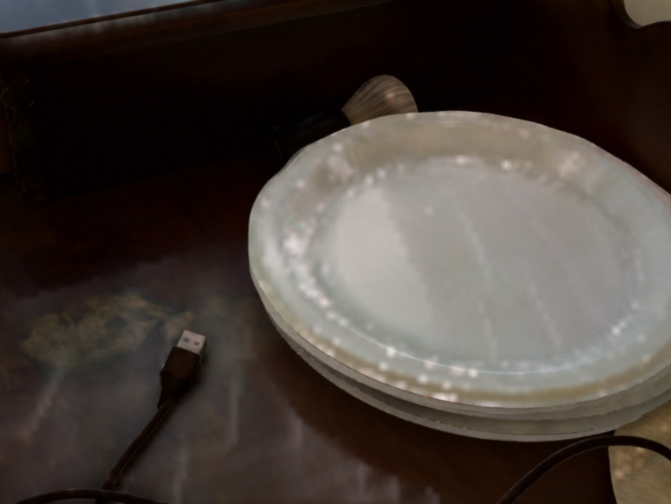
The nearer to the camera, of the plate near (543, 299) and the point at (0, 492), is the point at (0, 492).
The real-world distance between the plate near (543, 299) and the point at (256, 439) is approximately seventeen centimetres.
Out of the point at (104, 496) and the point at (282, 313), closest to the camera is the point at (104, 496).
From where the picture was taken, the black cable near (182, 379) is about forty-seven centimetres away.
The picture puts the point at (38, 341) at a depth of fifty centimetres.
